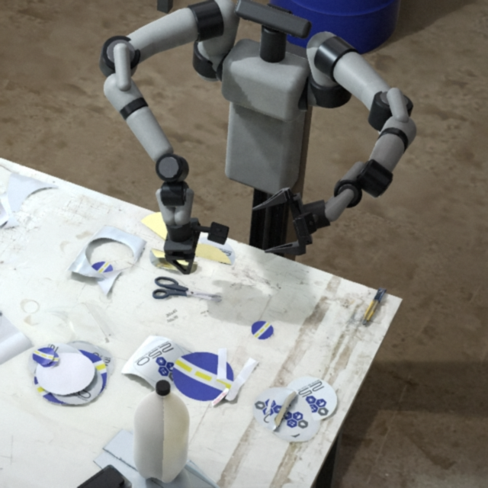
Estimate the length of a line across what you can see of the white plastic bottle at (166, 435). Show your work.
Actual size ~ 11.5 cm
Opposite edges: (133, 435), (189, 436)
Size in the image = sqrt((189 - 133)**2 + (436 - 435)**2) = 56 px
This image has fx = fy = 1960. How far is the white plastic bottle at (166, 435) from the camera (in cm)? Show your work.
Depth = focal length * actual size / size in the image = 1960 * 11.5 / 56 = 402.5 cm
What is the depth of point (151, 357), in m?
4.362
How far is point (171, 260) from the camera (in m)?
4.418
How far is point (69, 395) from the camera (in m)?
4.296
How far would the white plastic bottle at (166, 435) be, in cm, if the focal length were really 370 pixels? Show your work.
Depth = focal length * actual size / size in the image = 370 * 11.5 / 56 = 76.0 cm
